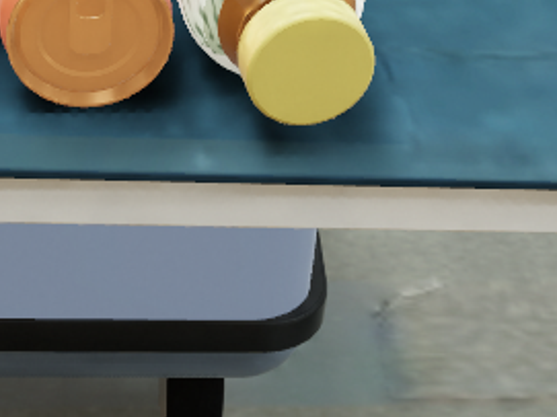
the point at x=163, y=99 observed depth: 0.696 meters
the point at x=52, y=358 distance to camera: 1.509 meters
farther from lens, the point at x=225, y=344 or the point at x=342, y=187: the point at x=225, y=344
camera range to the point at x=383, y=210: 0.688 meters
